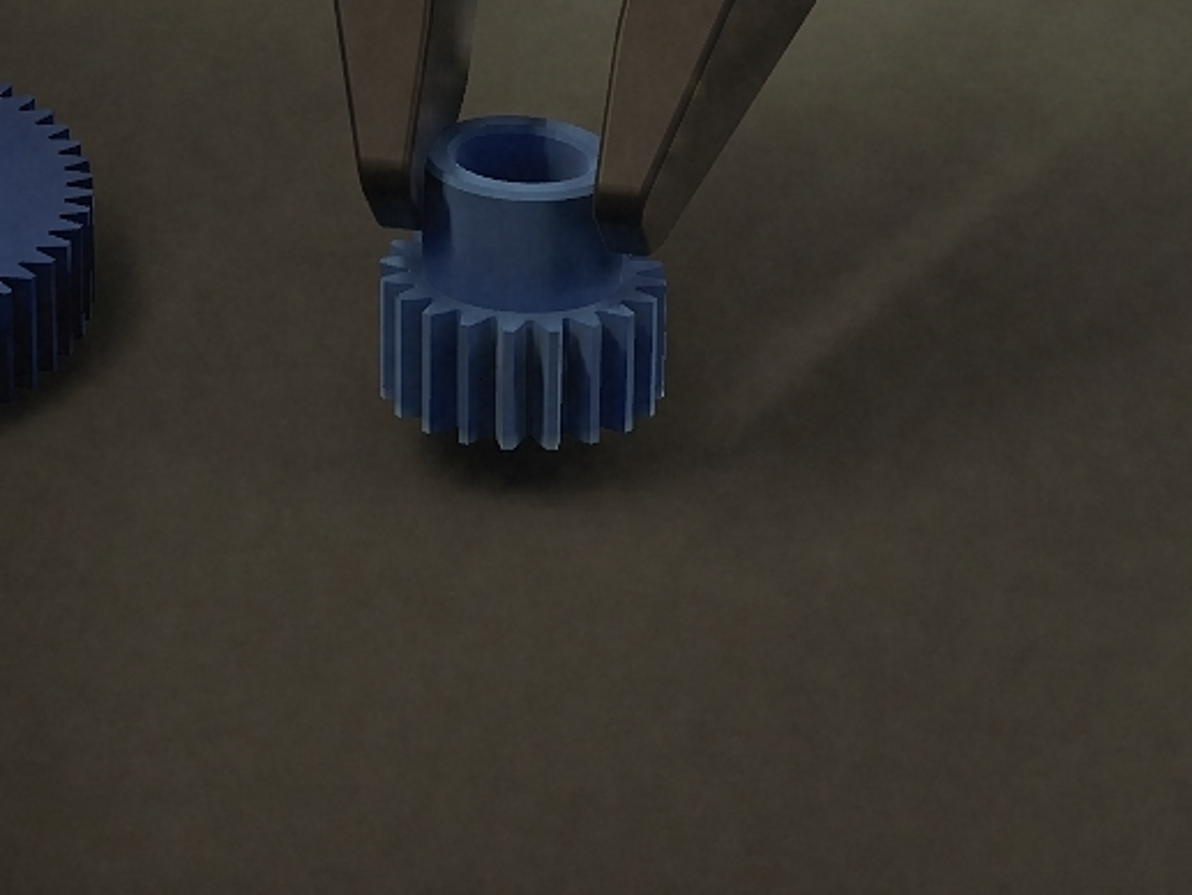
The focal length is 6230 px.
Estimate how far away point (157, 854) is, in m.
0.438
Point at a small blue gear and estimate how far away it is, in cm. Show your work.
Location: (473, 314)
Endpoints: (523, 115), (523, 440)
Span in the image = 440 - 115 = 325 px
Physical span ≈ 2.6 cm
Distance = focal length * physical span / span in the image = 6230 * 2.6 / 325 = 49.8 cm
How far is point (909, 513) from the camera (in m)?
0.489
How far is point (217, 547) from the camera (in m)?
0.477
